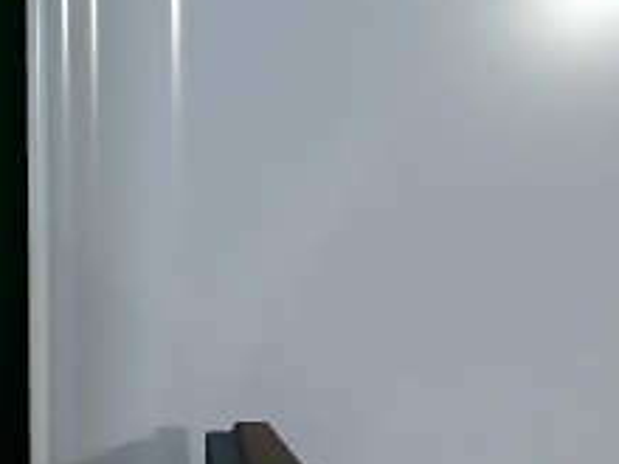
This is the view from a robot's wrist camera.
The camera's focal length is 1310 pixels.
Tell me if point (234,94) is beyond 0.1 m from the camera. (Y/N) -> Y.
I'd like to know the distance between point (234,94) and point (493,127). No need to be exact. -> That's roughly 0.03 m.
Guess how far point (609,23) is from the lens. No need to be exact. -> It's 0.17 m away.
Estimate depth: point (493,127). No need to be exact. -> Somewhere near 0.17 m.
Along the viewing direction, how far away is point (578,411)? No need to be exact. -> I'd estimate 0.17 m.
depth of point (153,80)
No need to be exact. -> 0.15 m.
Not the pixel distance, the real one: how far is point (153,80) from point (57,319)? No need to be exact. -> They're about 0.03 m apart.
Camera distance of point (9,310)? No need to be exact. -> It's roughly 0.15 m from the lens.
